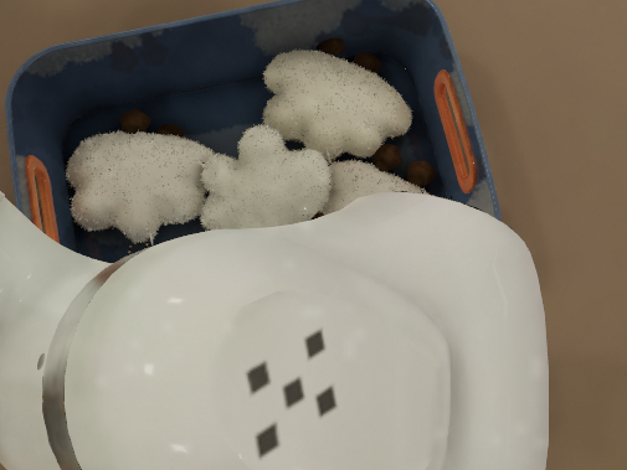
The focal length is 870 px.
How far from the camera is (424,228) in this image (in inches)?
11.66

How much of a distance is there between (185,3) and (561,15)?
28.7cm

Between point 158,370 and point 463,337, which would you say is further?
point 463,337

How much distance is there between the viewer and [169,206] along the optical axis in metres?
0.575

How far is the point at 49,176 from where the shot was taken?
582 mm

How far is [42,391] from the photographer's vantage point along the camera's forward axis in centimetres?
26.7

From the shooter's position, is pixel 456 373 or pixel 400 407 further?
pixel 456 373

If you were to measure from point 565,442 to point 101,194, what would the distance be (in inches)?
13.77

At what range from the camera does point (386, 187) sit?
22.58 inches

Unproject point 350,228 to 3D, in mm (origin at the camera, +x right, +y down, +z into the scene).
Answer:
(12, -2, 288)

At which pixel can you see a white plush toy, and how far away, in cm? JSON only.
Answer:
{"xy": [118, 168], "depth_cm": 57.3}

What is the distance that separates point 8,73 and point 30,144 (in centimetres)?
11.7

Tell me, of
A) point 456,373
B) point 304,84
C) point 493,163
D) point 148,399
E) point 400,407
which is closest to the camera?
point 148,399

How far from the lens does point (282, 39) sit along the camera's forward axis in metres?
0.597

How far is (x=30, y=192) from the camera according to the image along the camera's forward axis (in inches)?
21.25

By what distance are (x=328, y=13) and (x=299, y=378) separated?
15.43 inches

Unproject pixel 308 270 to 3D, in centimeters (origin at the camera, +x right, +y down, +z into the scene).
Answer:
(-0.1, 1.0, 24.9)

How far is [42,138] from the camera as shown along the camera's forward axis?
0.586 metres
